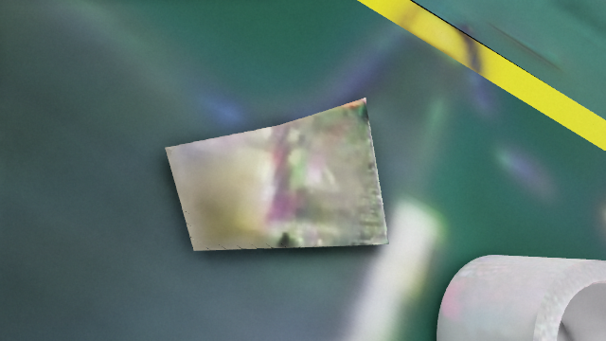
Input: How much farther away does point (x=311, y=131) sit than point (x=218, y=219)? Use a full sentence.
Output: From the viewpoint, point (x=311, y=131) is farther than point (x=218, y=219) by approximately 0.024 meters.
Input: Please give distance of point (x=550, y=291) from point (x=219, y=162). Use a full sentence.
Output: The vector from point (x=550, y=291) to point (x=219, y=162) has a length of 0.147 meters.
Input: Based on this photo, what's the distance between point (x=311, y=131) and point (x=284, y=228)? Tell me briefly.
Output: Straight-line distance, point (x=311, y=131) to point (x=284, y=228): 0.055 meters.
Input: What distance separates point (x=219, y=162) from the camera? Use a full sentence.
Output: Relative to the camera, point (x=219, y=162) sits at a depth of 0.111 meters.
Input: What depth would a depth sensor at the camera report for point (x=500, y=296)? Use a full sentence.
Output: The camera is separated from point (x=500, y=296) by 0.099 meters.
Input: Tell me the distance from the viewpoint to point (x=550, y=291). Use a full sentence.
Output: Looking through the camera, point (x=550, y=291) is about 0.087 meters away.
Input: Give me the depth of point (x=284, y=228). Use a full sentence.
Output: From the look of it, point (x=284, y=228) is 0.107 meters from the camera.
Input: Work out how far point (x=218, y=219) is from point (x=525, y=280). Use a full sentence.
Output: Point (x=218, y=219) and point (x=525, y=280) are 0.137 meters apart.
